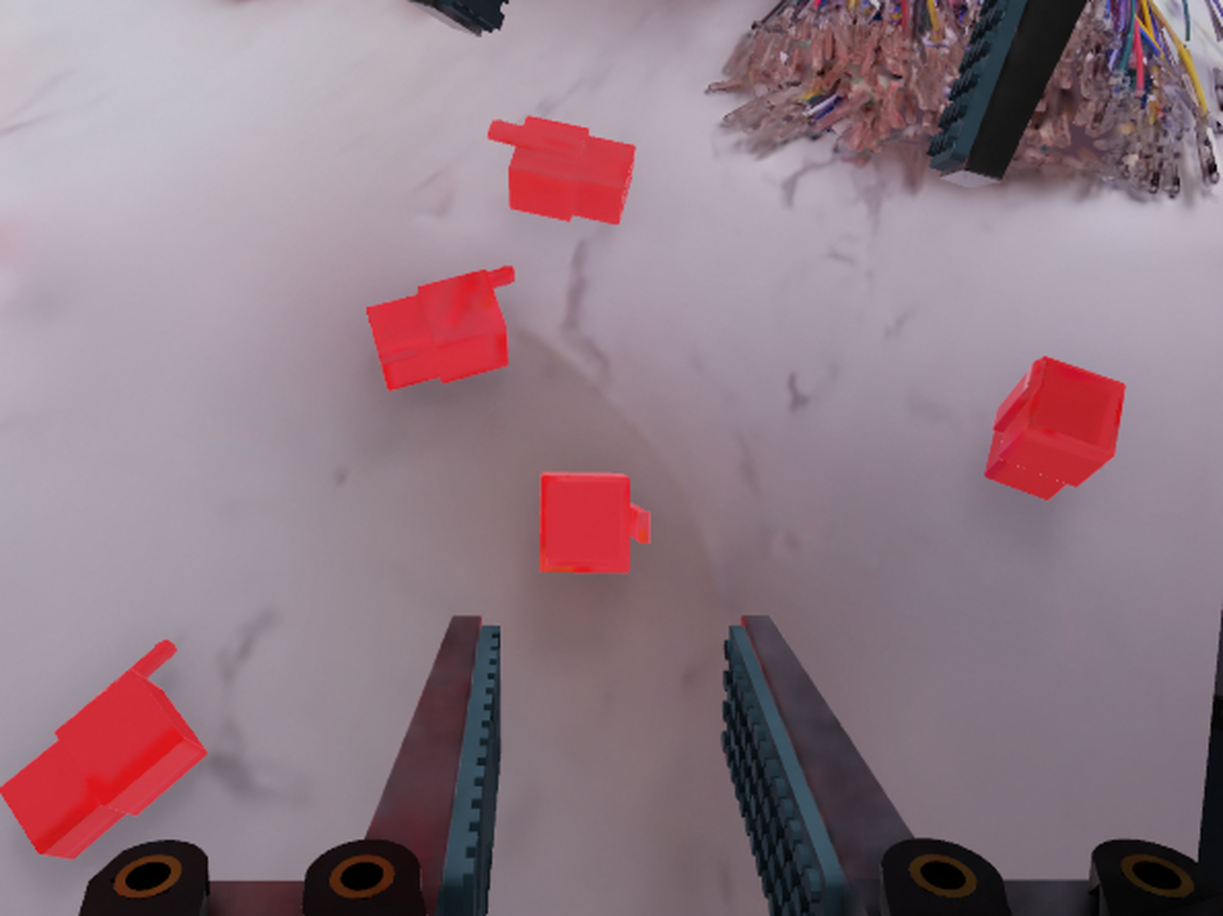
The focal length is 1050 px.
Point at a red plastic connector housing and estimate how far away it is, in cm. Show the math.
Pixel: (571, 188)
Endpoints: (511, 160), (629, 186)
Size in pixels = √((629 − 511)² + (186 − 160)²) = 121 px
Real size ≈ 2.9 cm
Distance = focal length × real size / size in pixels = 1050 × 2.9 / 121 = 25.2 cm
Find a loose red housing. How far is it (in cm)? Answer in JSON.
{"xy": [138, 744], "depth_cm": 18.7}
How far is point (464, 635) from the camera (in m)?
0.161
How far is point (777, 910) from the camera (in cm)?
13.0
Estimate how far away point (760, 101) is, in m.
0.285
